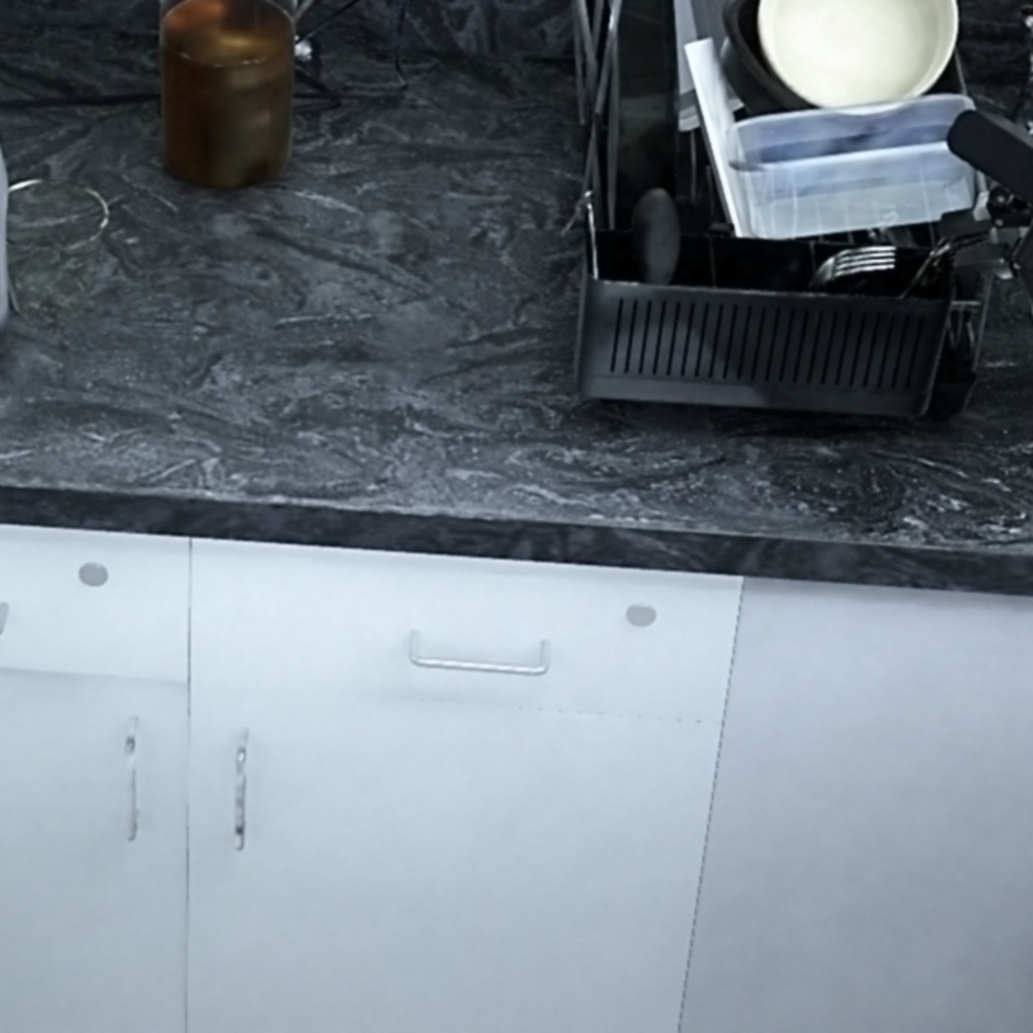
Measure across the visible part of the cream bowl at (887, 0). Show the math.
Real size ≈ 15.0 cm
Edge pixels: (758, 26), (955, 1)
Apparent size = √((955 - 758)² + (26 - 1)²) = 199 px
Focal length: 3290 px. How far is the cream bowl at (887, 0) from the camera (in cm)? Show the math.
Distance from the camera = focal length × real size / apparent size = 3290 × 15.0 / 199 = 248.0 cm
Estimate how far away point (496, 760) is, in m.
2.493
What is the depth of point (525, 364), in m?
2.471
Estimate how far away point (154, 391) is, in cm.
243.5
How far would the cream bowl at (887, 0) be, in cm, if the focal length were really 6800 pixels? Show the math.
Distance from the camera = focal length × real size / apparent size = 6800 × 15.0 / 199 = 512.6 cm
